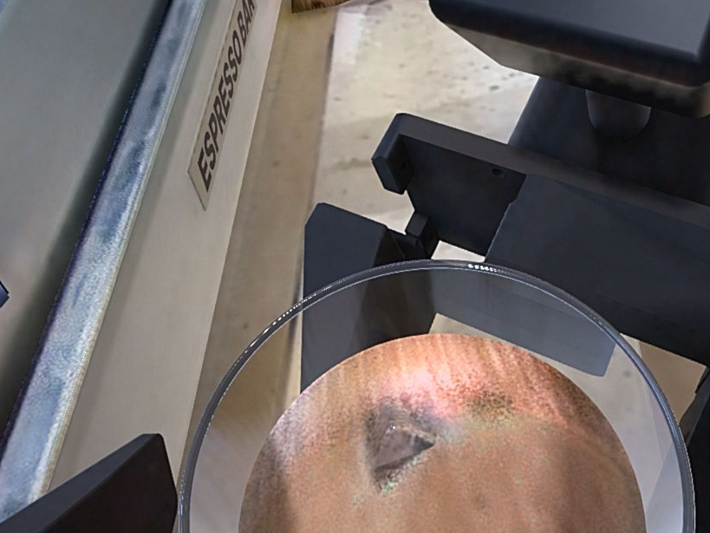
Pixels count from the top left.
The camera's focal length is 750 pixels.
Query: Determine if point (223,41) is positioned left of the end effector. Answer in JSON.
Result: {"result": true}
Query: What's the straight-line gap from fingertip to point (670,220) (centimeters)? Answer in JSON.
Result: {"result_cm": 7.2}
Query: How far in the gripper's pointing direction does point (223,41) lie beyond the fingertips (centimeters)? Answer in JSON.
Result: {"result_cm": 20.9}
